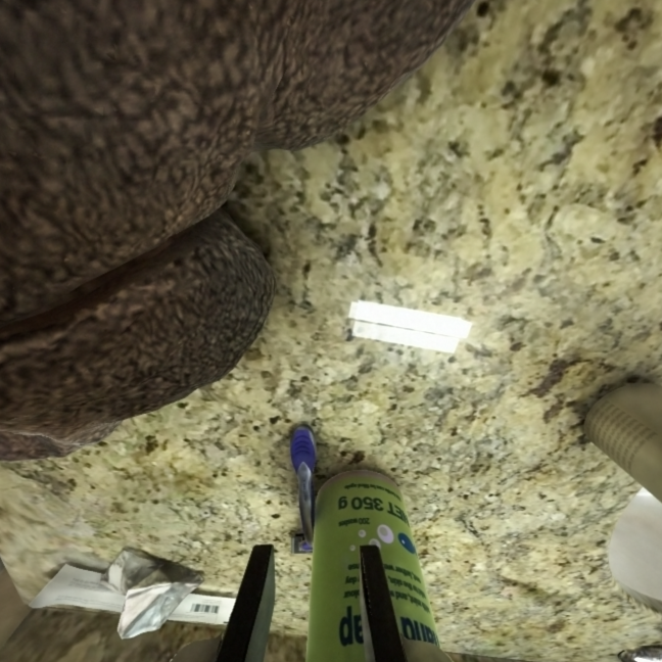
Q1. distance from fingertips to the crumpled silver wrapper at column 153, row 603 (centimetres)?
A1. 25.9

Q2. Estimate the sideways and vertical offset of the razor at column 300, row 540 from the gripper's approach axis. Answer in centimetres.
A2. left: 1.8, down: 9.6

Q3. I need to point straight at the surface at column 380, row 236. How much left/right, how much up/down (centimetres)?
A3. right: 3.1, up: 12.8

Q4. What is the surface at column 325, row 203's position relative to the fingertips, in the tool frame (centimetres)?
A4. right: 0.3, up: 14.2, forward: 4.9

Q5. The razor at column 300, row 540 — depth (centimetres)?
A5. 22.2

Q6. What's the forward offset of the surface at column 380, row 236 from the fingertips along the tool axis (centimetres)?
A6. 5.3

